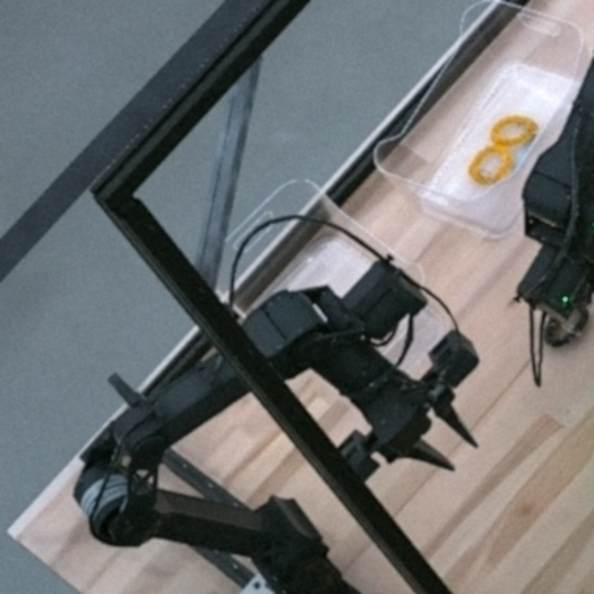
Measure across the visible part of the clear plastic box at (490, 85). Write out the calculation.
Real span ~ 27.3 cm
Edge pixels: (434, 220), (524, 8)
Apparent span = sqrt((524 - 434)**2 + (220 - 8)**2) = 230 px
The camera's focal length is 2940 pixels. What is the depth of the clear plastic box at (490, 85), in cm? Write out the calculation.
Depth = focal length * real span / apparent span = 2940 * 27.3 / 230 = 349.0 cm
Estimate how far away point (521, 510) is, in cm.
320.1
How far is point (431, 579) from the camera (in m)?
2.648
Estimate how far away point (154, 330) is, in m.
4.631
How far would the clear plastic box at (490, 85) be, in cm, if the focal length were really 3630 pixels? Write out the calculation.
Depth = focal length * real span / apparent span = 3630 * 27.3 / 230 = 430.9 cm
